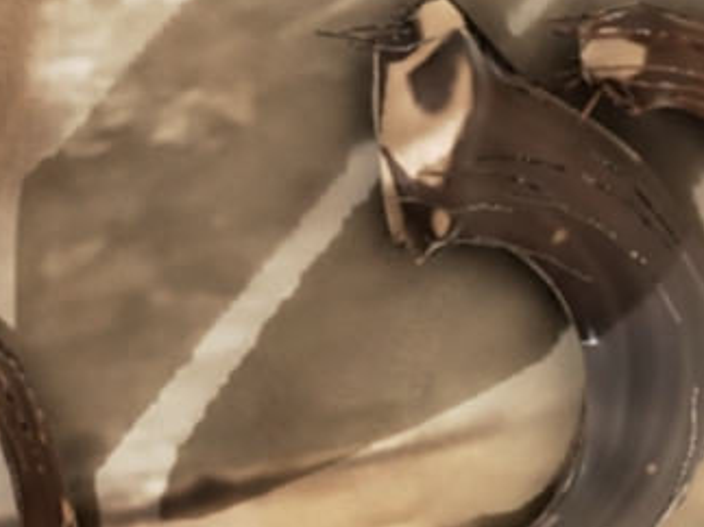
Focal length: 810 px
Input: please estimate depth for the point at (663, 229)
Output: Approximately 5.7 in
Input: What distance separates the point at (18, 390) from the camera?
Output: Approximately 4.6 in
Input: Less than 10 in between the lens and the point at (589, 255)?
Output: Yes
Input: Find out if the point at (386, 188) is farther than 9 in from the camera
Output: No
Input: Can you tell how far the point at (563, 114) is from the camera?
Output: Approximately 5.4 in
Input: How far into the scene is the point at (395, 231), counting from the camera?
Output: Approximately 5.3 in
